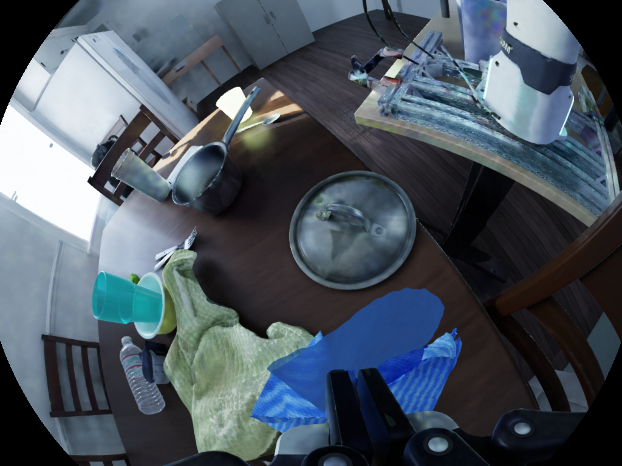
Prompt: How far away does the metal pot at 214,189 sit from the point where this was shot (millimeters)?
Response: 385 mm

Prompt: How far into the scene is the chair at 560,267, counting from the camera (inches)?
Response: 4.4 in

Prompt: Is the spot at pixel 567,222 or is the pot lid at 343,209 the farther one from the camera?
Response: the spot at pixel 567,222

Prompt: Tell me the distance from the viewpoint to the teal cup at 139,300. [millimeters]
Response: 311 mm

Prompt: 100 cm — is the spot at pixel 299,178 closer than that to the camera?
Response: yes

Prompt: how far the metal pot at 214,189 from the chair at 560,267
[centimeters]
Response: 49.7 cm

